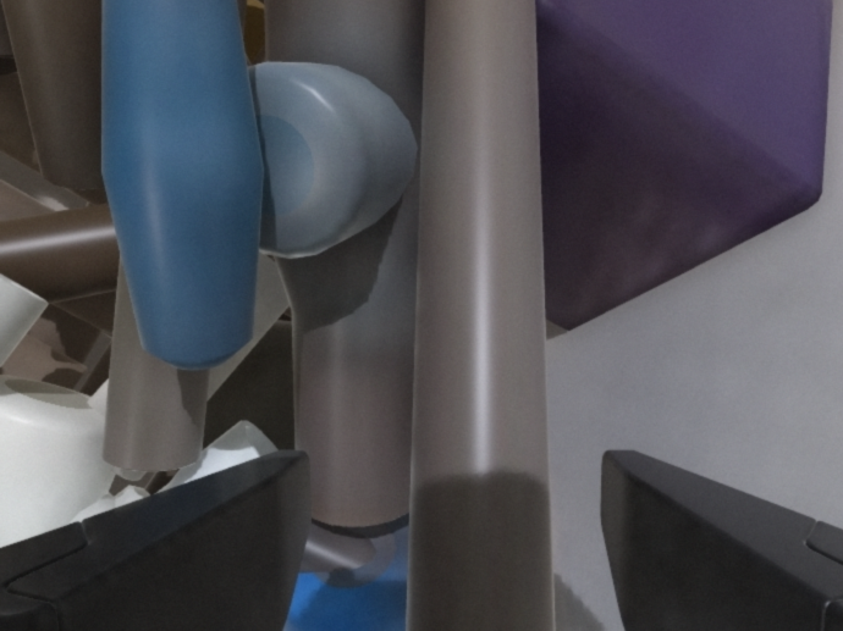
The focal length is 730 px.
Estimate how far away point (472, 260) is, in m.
0.107
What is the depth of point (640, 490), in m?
0.078
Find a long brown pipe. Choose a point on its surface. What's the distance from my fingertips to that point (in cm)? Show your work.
Where the fingertips would meet: at (456, 491), depth ≈ 9.8 cm
Long brown pipe: at (467, 167), depth ≈ 11.2 cm
Forward = object depth - fingertip depth = 11.2 - 9.8 = 1.4 cm
Right of the fingertips ≈ 0.1 cm
Down from the fingertips ≈ -4.6 cm
Distance = sqrt(forward^2 + right^2 + down^2) = sqrt(1.4^2 + 0.1^2 + (-4.6)^2) = 4.8 cm
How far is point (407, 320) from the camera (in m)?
0.150
